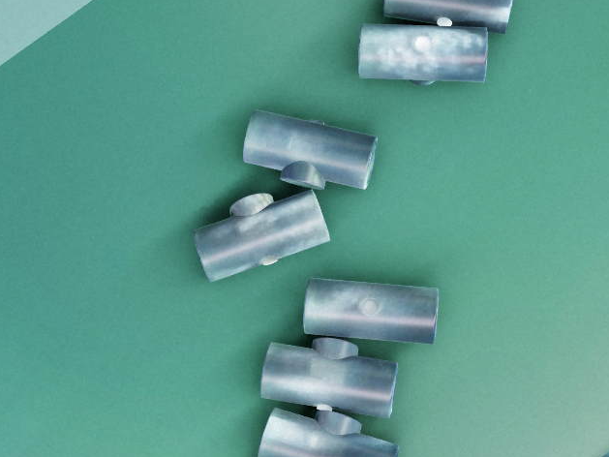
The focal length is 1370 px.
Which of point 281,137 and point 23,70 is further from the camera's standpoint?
point 23,70

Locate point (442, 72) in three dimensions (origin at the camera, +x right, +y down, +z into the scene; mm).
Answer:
(119, -135, 1180)

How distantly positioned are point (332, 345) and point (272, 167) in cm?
16.7

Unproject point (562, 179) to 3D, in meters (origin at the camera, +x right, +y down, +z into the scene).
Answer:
(0.225, -0.043, 1.196)

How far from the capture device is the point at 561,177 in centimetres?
119.7

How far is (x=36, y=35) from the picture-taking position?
49.58 inches

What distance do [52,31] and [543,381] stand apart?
1.781 feet

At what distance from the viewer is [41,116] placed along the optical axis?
1242mm

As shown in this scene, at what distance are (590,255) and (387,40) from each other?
10.01 inches

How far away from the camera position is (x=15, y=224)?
4.010 ft

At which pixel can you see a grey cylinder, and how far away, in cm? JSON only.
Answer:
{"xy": [294, 219], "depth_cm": 115.6}

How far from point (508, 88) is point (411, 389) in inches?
11.08

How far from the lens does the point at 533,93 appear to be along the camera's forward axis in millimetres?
1215

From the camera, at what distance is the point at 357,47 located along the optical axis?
123.5 cm

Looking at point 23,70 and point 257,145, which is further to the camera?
point 23,70

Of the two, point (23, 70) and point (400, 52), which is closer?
point (400, 52)

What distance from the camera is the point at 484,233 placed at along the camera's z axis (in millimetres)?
1191

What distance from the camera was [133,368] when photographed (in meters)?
1.19
